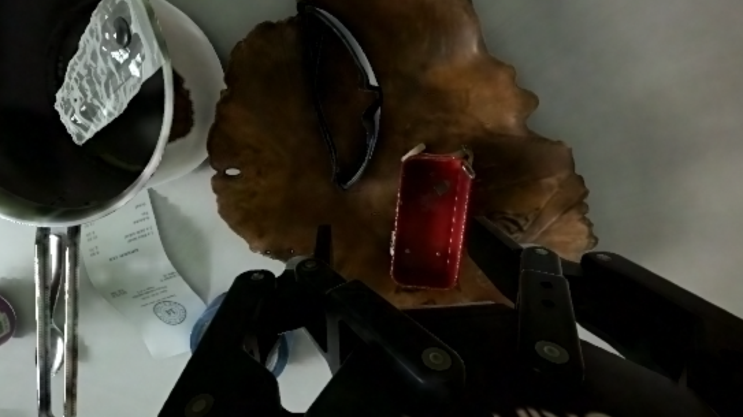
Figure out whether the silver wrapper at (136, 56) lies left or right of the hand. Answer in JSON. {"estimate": "left"}
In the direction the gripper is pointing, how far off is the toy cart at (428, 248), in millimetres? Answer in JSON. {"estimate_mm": 67}
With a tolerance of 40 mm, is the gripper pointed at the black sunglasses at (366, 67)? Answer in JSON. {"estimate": false}
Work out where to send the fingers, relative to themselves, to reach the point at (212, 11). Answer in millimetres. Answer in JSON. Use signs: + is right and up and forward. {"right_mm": -132, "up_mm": 135, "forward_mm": 141}
